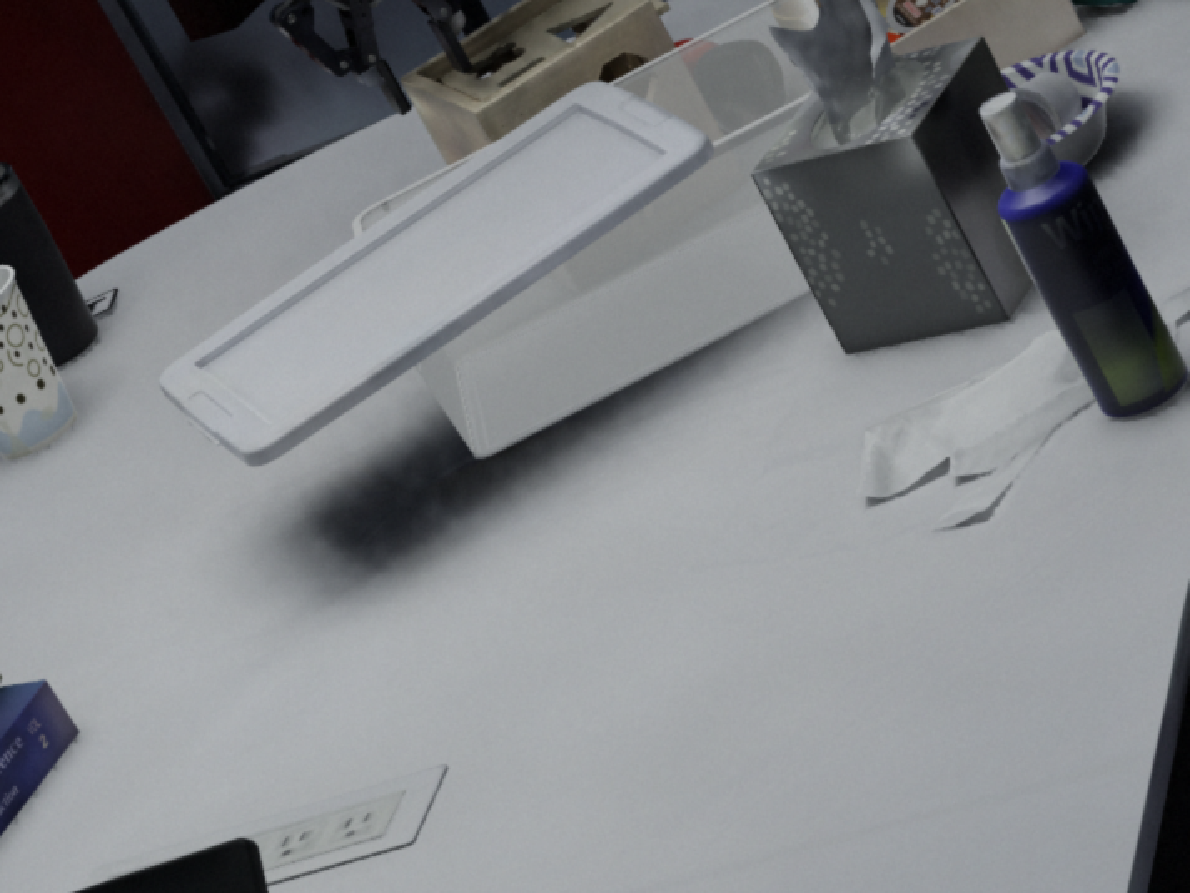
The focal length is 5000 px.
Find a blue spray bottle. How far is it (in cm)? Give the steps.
Pixel: (1089, 297)
Opposite edges: (1050, 313), (1136, 269)
Apparent size = √((1136 − 1050)² + (313 − 269)²) = 97 px
Physical size ≈ 5.1 cm
Depth = focal length × physical size ÷ apparent size = 5000 × 5.1 ÷ 97 = 262.9 cm
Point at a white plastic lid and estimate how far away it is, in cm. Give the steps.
Pixel: (368, 309)
Opposite edges: (197, 429), (664, 110)
Apparent size = √((664 − 197)² + (429 − 110)²) = 566 px
Physical size ≈ 34.6 cm
Depth = focal length × physical size ÷ apparent size = 5000 × 34.6 ÷ 566 = 305.7 cm
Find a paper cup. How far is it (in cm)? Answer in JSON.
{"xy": [25, 386], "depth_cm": 343.7}
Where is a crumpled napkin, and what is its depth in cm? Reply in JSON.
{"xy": [993, 426], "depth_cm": 272.8}
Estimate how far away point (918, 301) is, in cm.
287.7
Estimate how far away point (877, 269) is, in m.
2.877
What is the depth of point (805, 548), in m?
2.737
